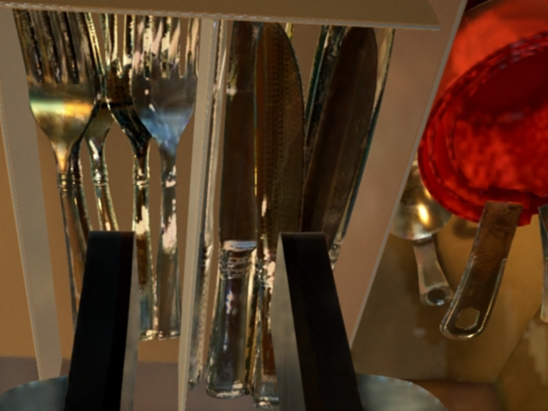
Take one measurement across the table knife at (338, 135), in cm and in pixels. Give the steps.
True size: about 2.0 cm
Edge pixels: (317, 131), (364, 142)
Size in pixels = sqrt((364 - 317)^2 + (142 - 131)^2) = 48 px
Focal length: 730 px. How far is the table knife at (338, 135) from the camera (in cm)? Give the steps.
Distance = focal length * true size / size in pixels = 730 * 2.0 / 48 = 30.4 cm
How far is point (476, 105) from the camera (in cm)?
28.7
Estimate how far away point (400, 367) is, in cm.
42.3
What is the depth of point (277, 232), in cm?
31.2
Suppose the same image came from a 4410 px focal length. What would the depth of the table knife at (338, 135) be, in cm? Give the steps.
Distance = focal length * true size / size in pixels = 4410 * 2.0 / 48 = 183.8 cm
